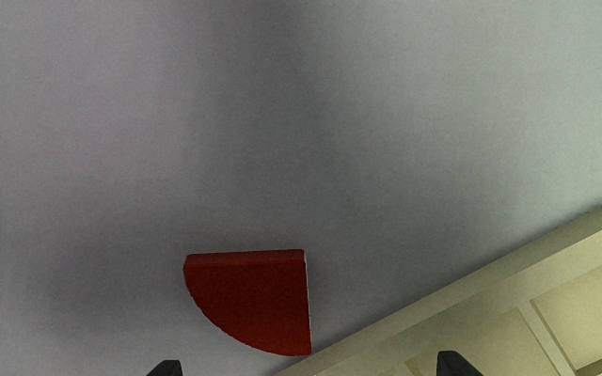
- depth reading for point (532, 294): 12.4 cm
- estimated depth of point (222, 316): 12.9 cm
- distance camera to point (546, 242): 12.3 cm
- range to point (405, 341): 12.9 cm
